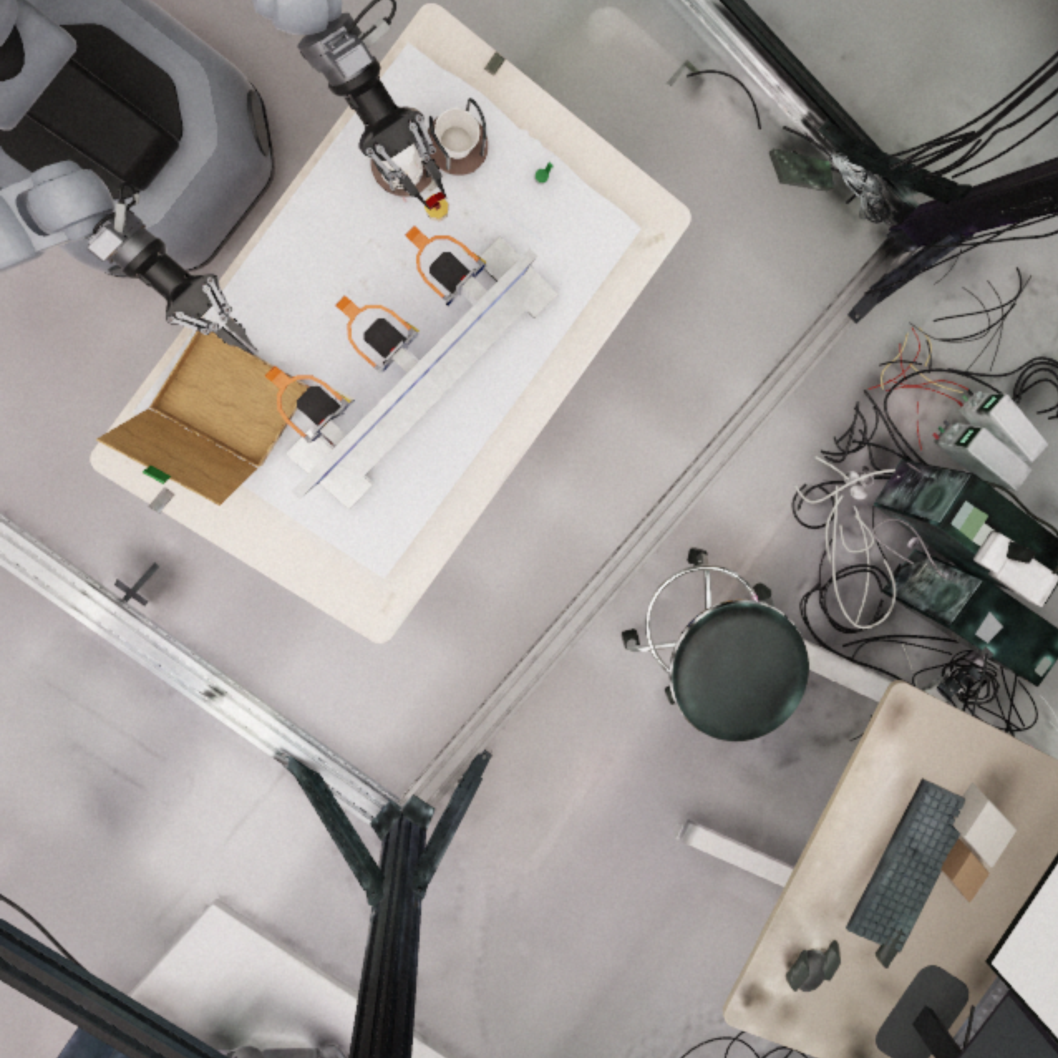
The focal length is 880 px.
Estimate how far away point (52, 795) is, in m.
2.101
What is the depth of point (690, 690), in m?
1.950
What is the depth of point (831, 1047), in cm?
186.3
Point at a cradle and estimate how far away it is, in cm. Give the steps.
Location: (378, 337)
Endpoints: (353, 346), (387, 308)
Size in pixels = √((387 - 353)² + (346 - 308)²) = 51 px
Physical size ≈ 7.9 cm
Distance = focal length × physical size / size in pixels = 880 × 7.9 / 51 = 136.3 cm
